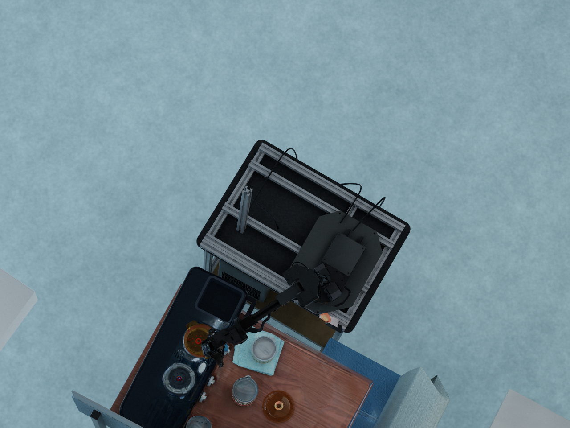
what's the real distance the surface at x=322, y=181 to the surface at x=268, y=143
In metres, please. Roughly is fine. About 0.2 m
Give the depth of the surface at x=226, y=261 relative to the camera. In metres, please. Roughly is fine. About 4.5 m
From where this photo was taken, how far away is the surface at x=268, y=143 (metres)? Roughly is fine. About 4.7 m
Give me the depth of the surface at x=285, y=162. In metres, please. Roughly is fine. About 4.6 m
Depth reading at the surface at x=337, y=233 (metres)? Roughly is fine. About 4.5 m
